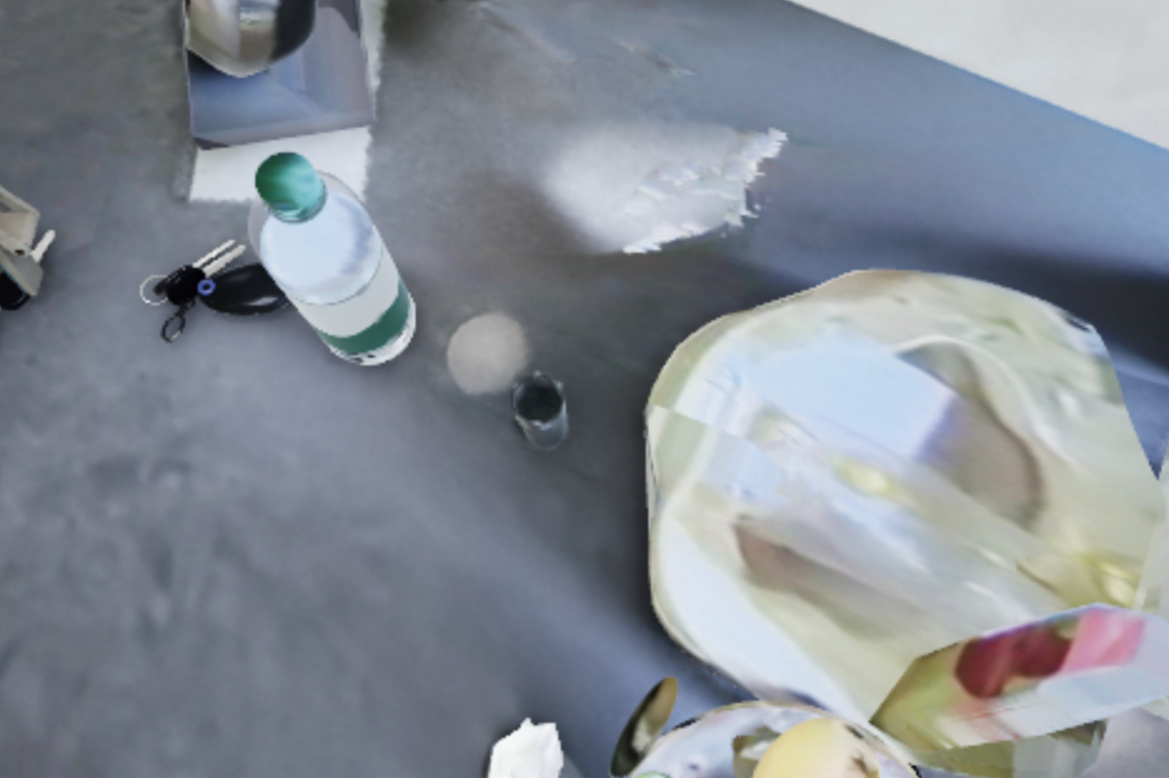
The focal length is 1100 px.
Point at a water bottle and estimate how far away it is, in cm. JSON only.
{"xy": [321, 276], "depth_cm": 61.8}
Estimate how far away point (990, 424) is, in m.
0.705
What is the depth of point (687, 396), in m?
0.704
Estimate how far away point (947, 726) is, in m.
0.617
